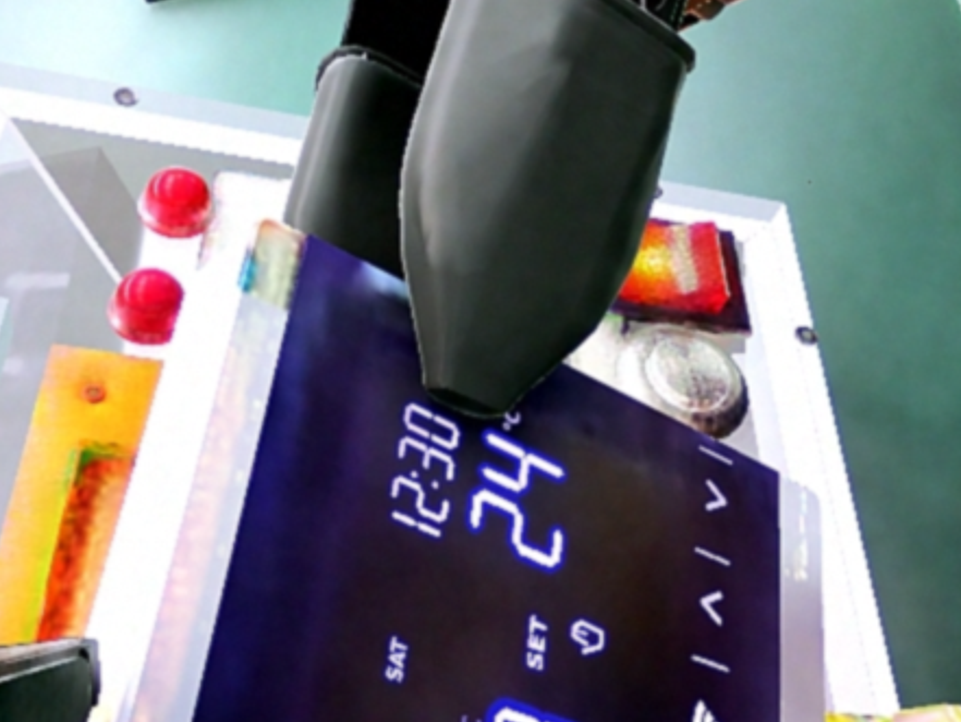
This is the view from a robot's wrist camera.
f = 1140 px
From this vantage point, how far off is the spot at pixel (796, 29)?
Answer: 36.8 cm
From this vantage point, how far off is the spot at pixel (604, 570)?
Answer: 12.6 cm
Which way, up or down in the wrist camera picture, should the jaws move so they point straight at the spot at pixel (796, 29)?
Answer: Up
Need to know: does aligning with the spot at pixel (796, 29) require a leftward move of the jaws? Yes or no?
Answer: No
